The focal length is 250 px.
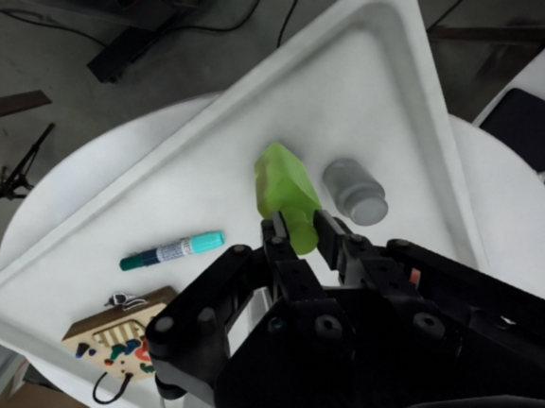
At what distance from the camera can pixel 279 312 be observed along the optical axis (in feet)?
0.273

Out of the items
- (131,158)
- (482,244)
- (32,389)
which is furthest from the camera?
(32,389)

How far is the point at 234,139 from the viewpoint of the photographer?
0.247m

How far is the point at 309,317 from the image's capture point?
2.78 inches

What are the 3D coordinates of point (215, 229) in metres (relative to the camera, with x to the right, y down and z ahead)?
(-0.072, 0.030, 0.301)

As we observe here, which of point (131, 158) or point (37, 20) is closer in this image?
point (131, 158)

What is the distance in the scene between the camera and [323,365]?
0.063 m

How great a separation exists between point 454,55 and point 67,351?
133.3 centimetres

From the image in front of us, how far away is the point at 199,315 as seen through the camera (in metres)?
0.078

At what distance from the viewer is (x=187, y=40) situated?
2.604 feet

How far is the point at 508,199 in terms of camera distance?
0.330 meters

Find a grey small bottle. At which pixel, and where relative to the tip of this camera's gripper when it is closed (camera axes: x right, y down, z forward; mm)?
(361, 207), offset (57, -11, 49)

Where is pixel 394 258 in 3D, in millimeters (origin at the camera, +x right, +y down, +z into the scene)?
(52, 24, 120)

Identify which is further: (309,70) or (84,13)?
(84,13)

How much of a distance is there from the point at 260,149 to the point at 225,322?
0.618ft

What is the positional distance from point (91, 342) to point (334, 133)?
0.441m

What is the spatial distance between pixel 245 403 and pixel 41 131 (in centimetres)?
124.8

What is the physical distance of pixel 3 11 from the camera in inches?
26.64
